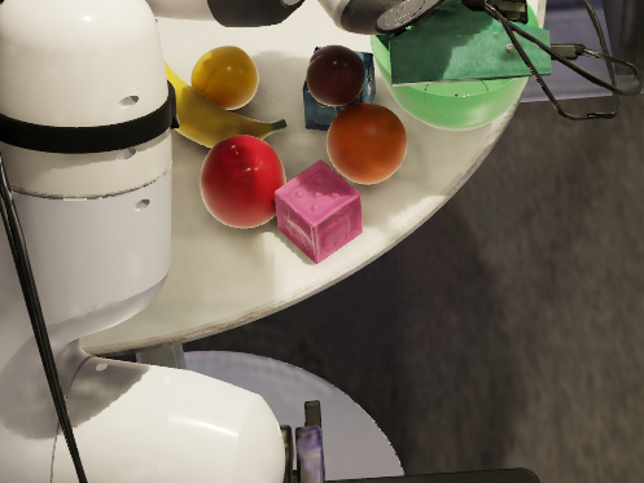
Operator: Estimate the real-world distance between the orange fruit at (373, 159) and the toy apple at (228, 192). (in metres)
Robot: about 0.13 meters
Operator: What's the depth to the spot at pixel (207, 119)? (in metres)
Robot: about 1.77 meters
Operator: Find the distance between the pink cube at (316, 197) and the camera. (in metres)
Robot: about 1.69 meters
Operator: How far away does the orange fruit at (373, 159) sit from the point where this was shot? (in metres)
Robot: about 1.71 meters
Operator: Find the distance between the spot at pixel (590, 152) and the camera. (in metres)
Robot: about 3.17 meters
